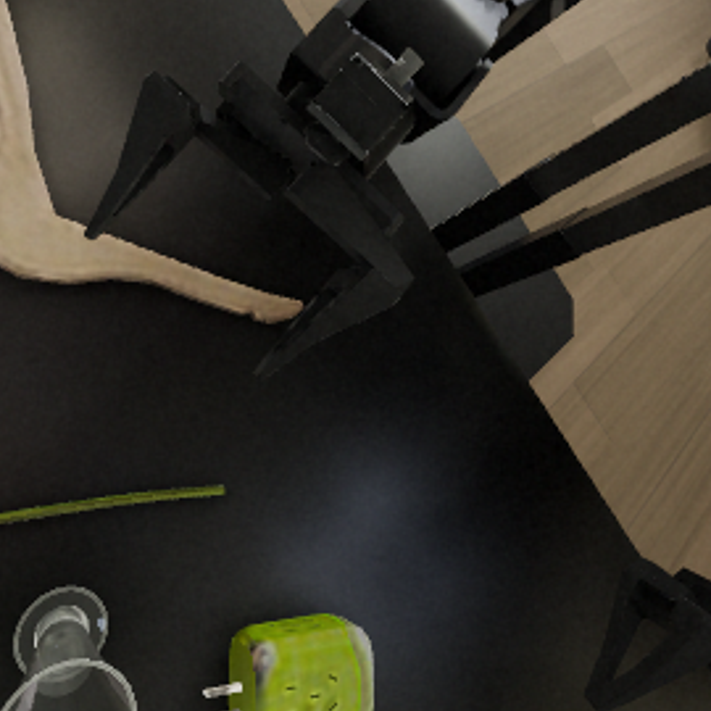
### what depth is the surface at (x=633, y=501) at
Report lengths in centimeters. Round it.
The surface at (x=633, y=501) sits about 162 cm away.

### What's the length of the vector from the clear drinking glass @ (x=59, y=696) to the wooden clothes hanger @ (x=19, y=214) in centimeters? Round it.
Just about 26 cm.

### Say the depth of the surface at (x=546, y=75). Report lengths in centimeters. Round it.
176 cm, roughly.

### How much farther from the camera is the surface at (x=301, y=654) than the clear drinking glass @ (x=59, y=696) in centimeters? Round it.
The surface at (x=301, y=654) is 5 cm farther back.

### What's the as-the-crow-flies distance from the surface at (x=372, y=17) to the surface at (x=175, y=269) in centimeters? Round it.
About 21 cm apart.

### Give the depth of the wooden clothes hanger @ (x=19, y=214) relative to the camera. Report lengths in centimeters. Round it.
Depth: 34 cm.

